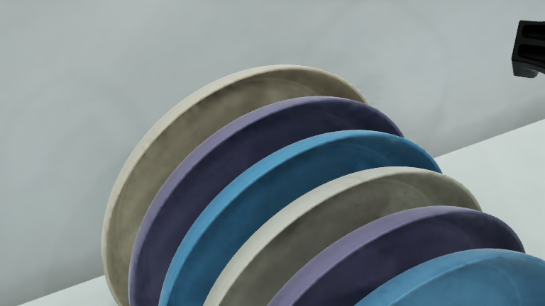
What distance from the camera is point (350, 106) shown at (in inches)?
24.60

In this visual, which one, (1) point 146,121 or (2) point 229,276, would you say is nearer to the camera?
(2) point 229,276

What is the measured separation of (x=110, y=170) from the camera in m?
0.739

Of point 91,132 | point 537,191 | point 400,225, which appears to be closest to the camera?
point 400,225

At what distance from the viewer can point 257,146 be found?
61.5 cm

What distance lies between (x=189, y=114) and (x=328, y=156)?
0.285ft

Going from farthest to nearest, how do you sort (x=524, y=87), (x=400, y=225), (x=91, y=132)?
(x=524, y=87), (x=91, y=132), (x=400, y=225)

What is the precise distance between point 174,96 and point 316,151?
0.168m

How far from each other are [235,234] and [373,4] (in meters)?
0.247

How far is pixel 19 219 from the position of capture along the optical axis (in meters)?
0.727

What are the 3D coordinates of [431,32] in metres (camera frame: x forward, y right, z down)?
(0.808, 0.121, -0.092)

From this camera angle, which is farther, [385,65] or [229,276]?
[385,65]

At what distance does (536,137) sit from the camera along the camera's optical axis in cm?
87.1

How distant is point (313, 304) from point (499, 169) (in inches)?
13.56

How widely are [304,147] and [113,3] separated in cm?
17.9

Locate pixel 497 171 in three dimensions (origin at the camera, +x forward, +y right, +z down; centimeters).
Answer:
(84.0, 17.8, 1.4)

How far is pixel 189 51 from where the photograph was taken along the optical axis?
70.9 cm

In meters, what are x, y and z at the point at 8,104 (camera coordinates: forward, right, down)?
(0.666, -0.166, -0.031)

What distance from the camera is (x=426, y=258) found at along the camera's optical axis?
57.5 centimetres

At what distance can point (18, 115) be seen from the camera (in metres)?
0.674

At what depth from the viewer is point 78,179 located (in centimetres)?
73.0

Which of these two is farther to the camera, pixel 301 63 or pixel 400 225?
pixel 301 63

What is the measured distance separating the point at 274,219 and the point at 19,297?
1.024 ft
